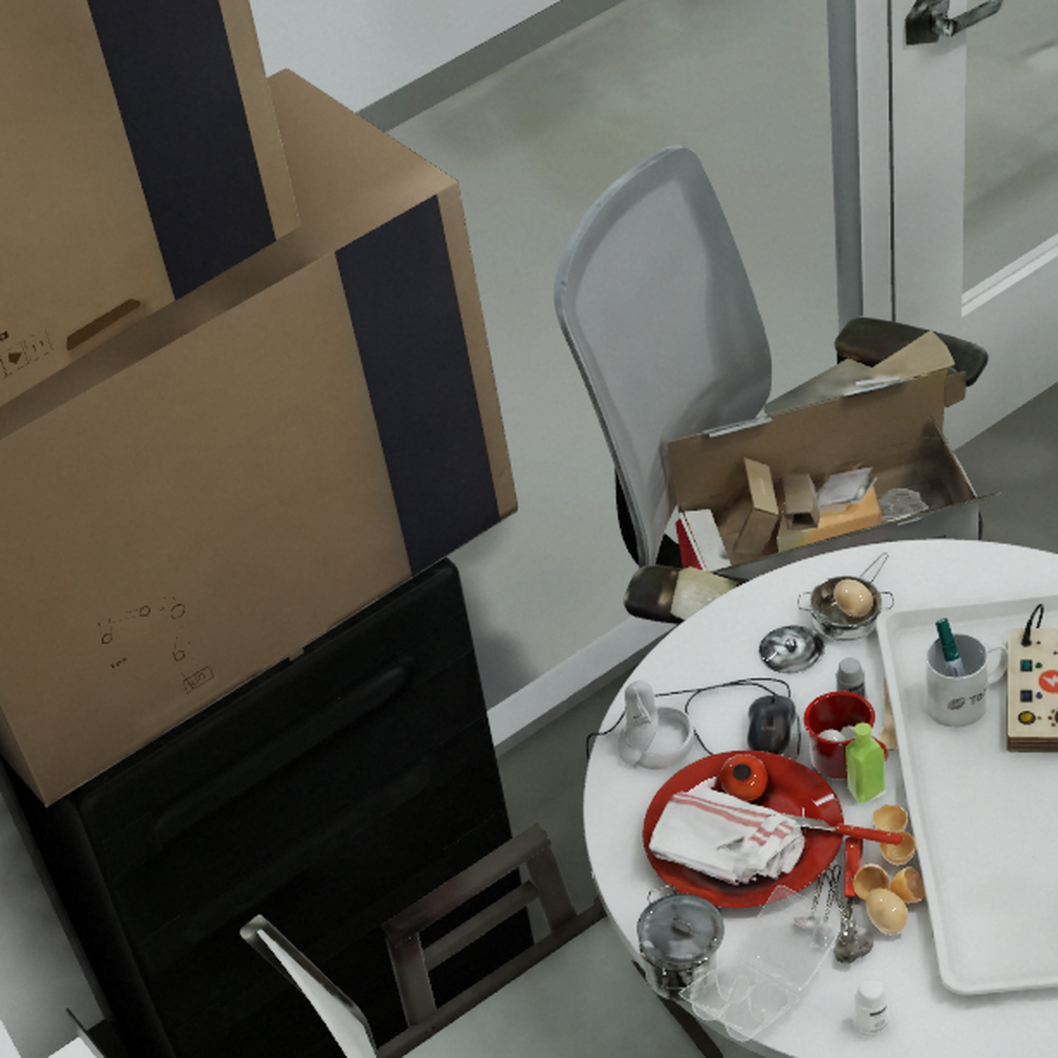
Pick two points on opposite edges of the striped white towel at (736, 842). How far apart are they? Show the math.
Physical size ~ 15.9 cm
Endpoints: (661, 815), (778, 857)
Size in pixels = sqrt((778 - 661)**2 + (857 - 815)**2) = 124 px
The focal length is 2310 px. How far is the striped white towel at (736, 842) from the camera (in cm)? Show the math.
Depth = focal length * physical size / size in pixels = 2310 * 15.9 / 124 = 296.2 cm
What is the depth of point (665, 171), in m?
3.418
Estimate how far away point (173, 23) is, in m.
2.452
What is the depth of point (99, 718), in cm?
288.2
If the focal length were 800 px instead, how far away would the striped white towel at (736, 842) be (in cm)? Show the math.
Depth = focal length * physical size / size in pixels = 800 * 15.9 / 124 = 102.6 cm
